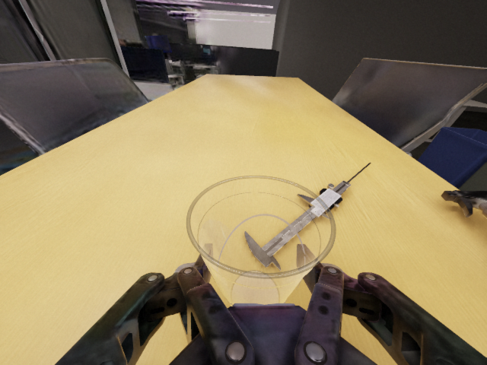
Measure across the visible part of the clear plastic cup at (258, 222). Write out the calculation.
True span: about 8.9 cm
Edges: (231, 178), (296, 285)
Span in the image = sqrt((296 - 231)^2 + (285 - 178)^2) = 125 px
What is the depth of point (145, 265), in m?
0.198
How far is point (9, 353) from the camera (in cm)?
13.7
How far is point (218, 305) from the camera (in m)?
0.070
